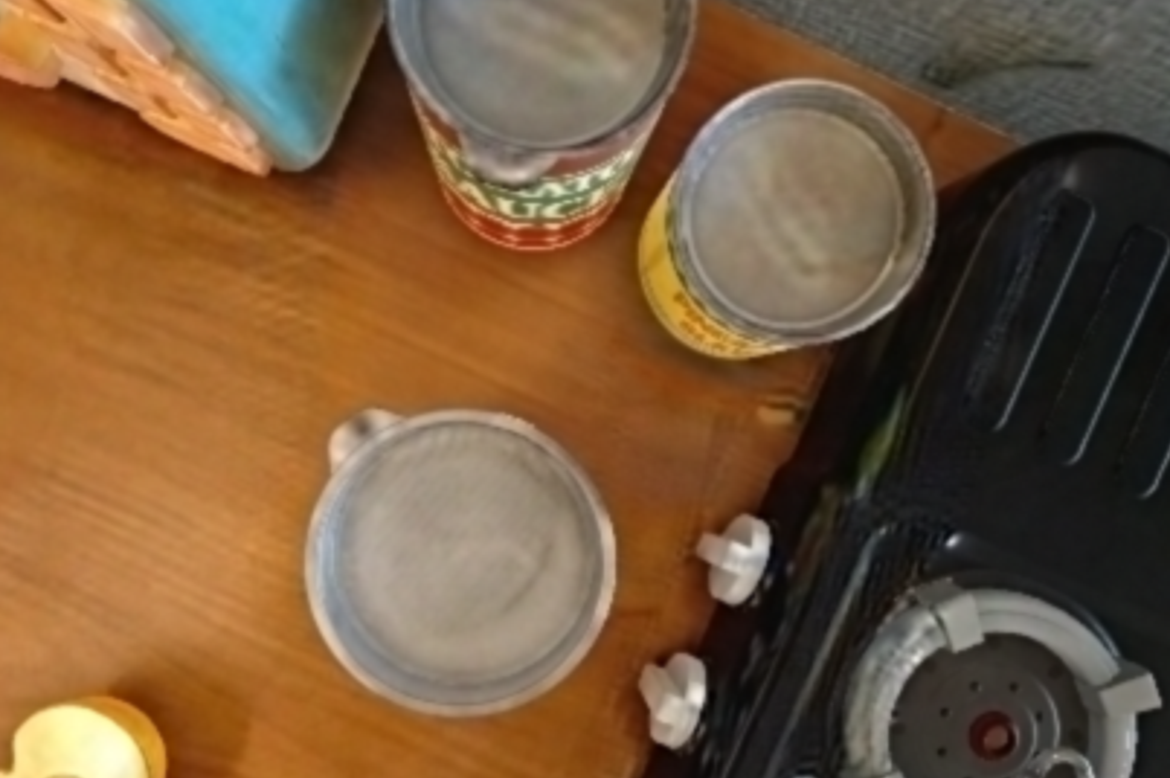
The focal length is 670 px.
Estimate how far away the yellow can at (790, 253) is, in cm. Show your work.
Physical span ~ 6.6 cm
Endpoints: (757, 87), (809, 345)
Span in pixels = sqrt((809 - 757)**2 + (345 - 87)**2) = 263 px
Depth = focal length * physical span / span in pixels = 670 * 6.6 / 263 = 16.8 cm
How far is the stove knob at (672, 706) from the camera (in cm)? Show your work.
Physical span ~ 2.8 cm
Endpoints: (672, 658), (672, 748)
Span in pixels = 748 - 658 = 90 px
Depth = focal length * physical span / span in pixels = 670 * 2.8 / 90 = 20.8 cm
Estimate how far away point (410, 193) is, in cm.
22.3
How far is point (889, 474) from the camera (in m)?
0.186
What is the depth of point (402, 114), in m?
0.222
